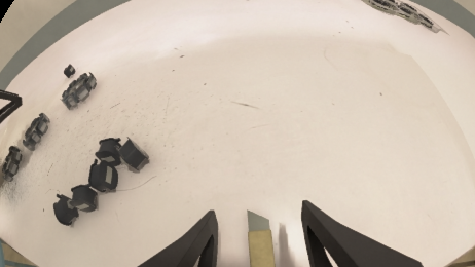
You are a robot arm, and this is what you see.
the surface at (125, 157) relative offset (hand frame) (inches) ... left by 5.1, up by 0.1, forward by 2.7
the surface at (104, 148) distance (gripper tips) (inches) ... 7.3
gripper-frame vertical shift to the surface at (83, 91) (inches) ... up by 2.8
